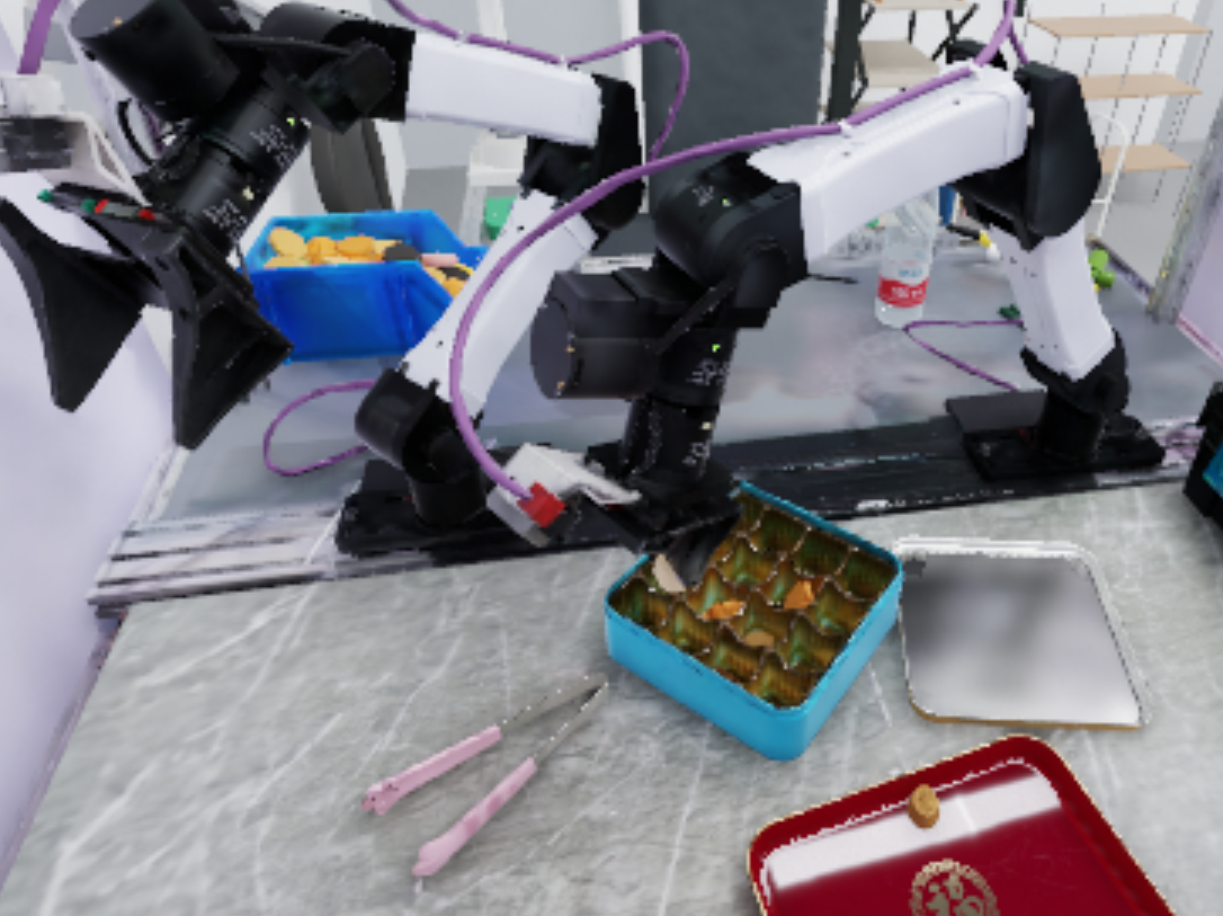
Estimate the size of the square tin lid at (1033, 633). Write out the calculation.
Actual size ≈ 18.8 cm
Edge pixels: (899, 633), (1124, 633)
Size in the image = 1124 − 899 = 225 px
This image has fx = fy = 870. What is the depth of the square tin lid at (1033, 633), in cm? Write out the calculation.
Distance = focal length × actual size / size in the image = 870 × 18.8 / 225 = 72.7 cm
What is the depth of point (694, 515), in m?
0.563
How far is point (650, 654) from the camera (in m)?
0.662
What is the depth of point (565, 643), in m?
0.715
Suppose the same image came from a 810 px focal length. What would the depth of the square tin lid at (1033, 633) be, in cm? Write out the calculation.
Distance = focal length × actual size / size in the image = 810 × 18.8 / 225 = 67.7 cm
